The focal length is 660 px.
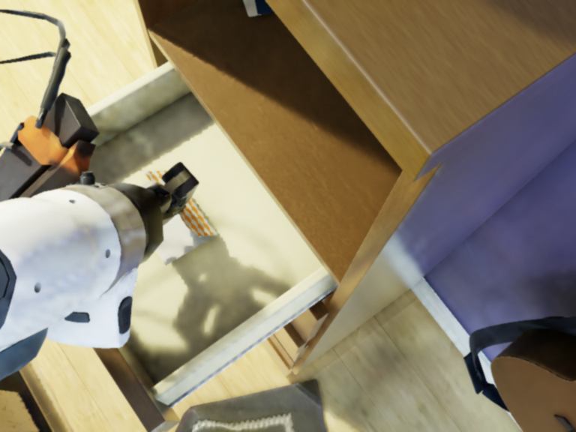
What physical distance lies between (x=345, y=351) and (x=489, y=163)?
1.328 meters

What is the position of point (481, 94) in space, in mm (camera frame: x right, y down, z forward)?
(80, -50, 272)

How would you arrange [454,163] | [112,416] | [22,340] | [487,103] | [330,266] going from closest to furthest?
[487,103]
[454,163]
[22,340]
[330,266]
[112,416]

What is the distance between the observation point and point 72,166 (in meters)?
0.530

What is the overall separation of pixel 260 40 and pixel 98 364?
120.0cm

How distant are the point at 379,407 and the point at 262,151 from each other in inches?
45.74

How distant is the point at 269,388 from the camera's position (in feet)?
5.476

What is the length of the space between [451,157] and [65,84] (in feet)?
5.834

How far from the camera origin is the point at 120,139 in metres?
0.790

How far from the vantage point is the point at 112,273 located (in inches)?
19.07

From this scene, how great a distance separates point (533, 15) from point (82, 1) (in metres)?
1.922

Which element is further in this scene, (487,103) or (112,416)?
(112,416)

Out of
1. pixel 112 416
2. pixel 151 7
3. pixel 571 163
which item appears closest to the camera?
pixel 151 7

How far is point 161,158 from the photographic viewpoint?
0.785 meters

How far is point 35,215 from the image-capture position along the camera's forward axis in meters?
0.417

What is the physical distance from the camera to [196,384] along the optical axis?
0.704 meters

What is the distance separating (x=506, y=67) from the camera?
10.86 inches

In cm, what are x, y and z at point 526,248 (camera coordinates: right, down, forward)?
(41.6, 5.7, 114.0)

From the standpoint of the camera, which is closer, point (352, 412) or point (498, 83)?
point (498, 83)

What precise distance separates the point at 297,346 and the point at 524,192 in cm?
43.3

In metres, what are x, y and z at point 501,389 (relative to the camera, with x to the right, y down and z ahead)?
(0.356, 0.290, 1.093)

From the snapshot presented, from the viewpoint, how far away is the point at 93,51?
1936 mm

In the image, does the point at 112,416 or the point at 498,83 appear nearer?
the point at 498,83
